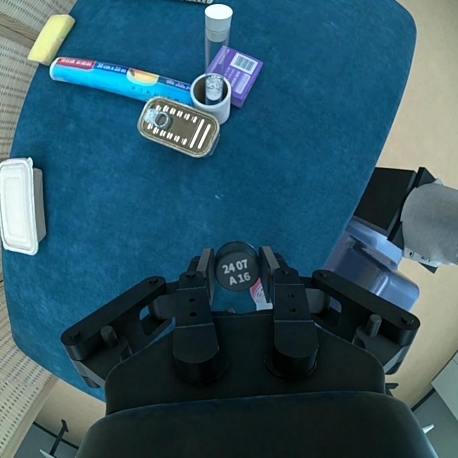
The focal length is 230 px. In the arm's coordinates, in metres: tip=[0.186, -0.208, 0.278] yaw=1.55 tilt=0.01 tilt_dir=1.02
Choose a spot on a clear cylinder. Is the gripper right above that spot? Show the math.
Clear cylinder: at (214, 61)
Where the gripper would land: (231, 206)
Error right in the picture ≈ -0.011 m
Error up in the picture ≈ 0.165 m
Picture right, in the arm's axes = (cos(yaw), sin(yaw)) = (cos(1.55), sin(1.55)) = (0.021, 1.000)
Picture up, in the arm's axes = (-sin(yaw), cos(yaw)) = (-1.000, 0.021)
Move = error right * picture right + error up * picture up = -0.011 * (0.021, 1.000) + 0.165 * (-1.000, 0.021) = (-0.165, -0.008) m
Target = tip + move = (0.186, -0.208) + (-0.165, -0.008) = (0.021, -0.216) m
Distance to move = sqrt((-0.165)^2 + (-0.008)^2) = 0.165 m
Lined up (within 0.02 m)? 0.165 >= 0.02, so no
